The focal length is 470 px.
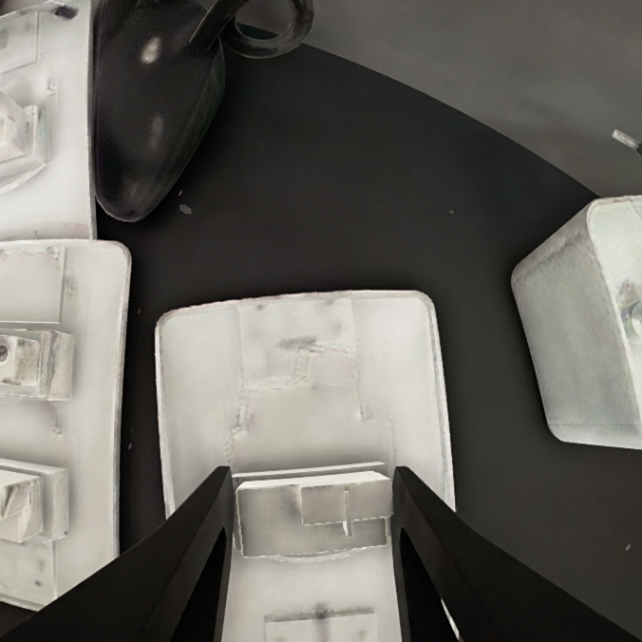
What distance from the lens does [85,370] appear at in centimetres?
12.8

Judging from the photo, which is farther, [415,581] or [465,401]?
[465,401]

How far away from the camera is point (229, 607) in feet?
0.382

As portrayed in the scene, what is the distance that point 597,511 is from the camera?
5.21 inches

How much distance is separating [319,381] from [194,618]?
7.2 cm

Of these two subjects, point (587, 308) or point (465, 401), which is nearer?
point (587, 308)

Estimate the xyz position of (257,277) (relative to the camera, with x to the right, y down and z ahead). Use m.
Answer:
(-0.019, -0.013, 0.143)

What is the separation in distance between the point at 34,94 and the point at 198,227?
0.278 ft

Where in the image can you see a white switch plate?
(44, 408)

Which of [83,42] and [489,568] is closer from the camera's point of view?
[489,568]

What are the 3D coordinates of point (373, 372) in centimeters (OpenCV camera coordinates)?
(1.5, 1.5, 13.4)

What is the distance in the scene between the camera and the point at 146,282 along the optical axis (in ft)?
0.465

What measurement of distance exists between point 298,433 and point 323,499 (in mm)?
36

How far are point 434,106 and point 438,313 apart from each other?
0.080 metres

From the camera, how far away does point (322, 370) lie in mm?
132

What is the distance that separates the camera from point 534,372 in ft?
0.463

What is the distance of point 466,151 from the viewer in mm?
157

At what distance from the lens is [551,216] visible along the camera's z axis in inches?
6.04
